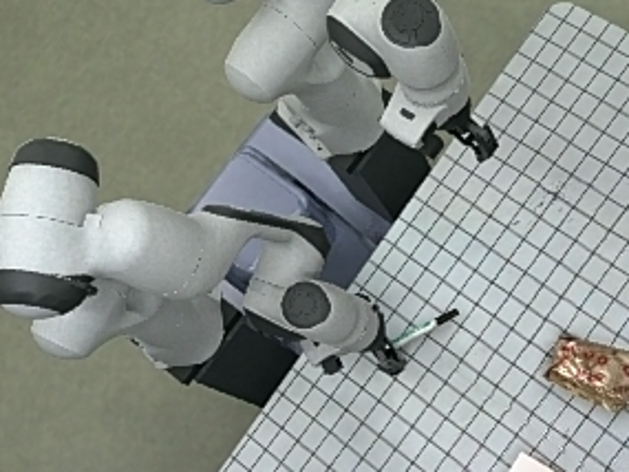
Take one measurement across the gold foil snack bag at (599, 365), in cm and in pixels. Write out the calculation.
Real size ≈ 9.6 cm
Opposite edges: (585, 398), (609, 346)
Size in pixels = √((609 - 585)² + (398 - 346)²) = 57 px
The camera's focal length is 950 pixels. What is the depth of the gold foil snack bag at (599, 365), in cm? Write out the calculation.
Distance from the camera = focal length · real size / size in pixels = 950 · 9.6 / 57 = 160.0 cm
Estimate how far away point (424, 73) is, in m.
1.134
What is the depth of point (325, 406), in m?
1.693
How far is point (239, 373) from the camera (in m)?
1.887
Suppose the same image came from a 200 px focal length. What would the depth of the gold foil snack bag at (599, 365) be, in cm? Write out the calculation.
Distance from the camera = focal length · real size / size in pixels = 200 · 9.6 / 57 = 33.7 cm
